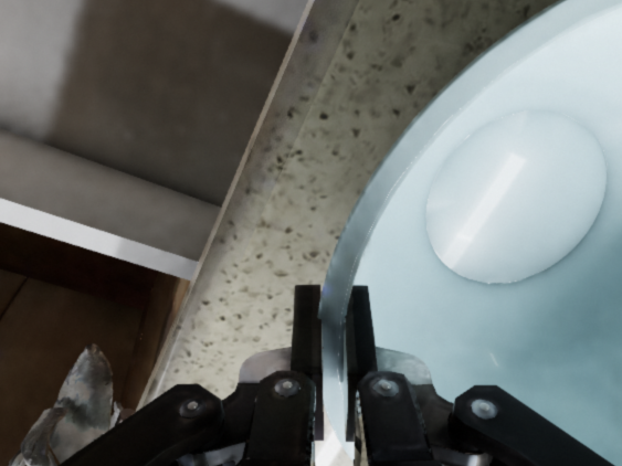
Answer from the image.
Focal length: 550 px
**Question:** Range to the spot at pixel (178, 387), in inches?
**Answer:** 4.3 inches, roughly.

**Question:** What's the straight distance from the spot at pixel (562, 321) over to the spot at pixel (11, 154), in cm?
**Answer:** 28.5 centimetres

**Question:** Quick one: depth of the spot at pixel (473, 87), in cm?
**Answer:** 11.3 centimetres or so.

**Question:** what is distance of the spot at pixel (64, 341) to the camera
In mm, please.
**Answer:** The depth is 939 millimetres.

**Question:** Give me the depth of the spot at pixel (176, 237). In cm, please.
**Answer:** The camera is 29.0 centimetres from the spot at pixel (176, 237).

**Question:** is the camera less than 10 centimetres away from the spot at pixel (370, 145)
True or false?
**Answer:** false

